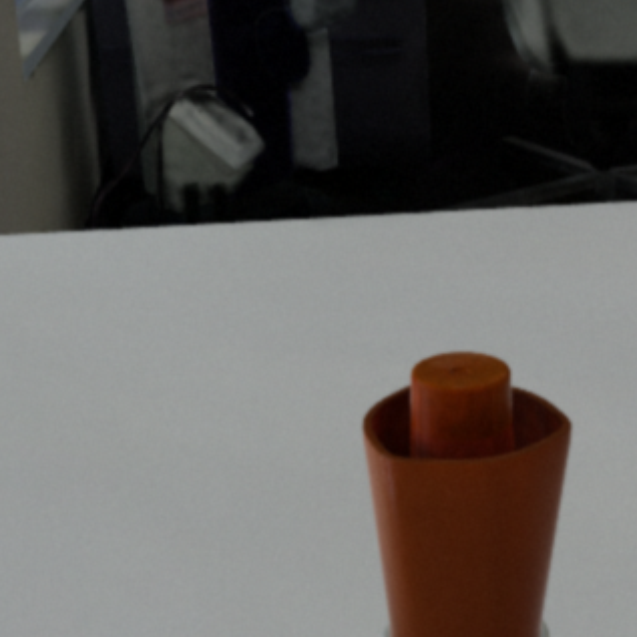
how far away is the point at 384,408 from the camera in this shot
approx. 0.151 m
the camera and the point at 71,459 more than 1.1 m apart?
no
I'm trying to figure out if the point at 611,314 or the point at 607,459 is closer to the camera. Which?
the point at 607,459
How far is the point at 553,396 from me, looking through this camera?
approx. 0.451 m
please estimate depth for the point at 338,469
approx. 0.414 m
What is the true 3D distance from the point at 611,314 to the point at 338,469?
approx. 0.138 m
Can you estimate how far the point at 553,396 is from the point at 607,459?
approx. 0.044 m
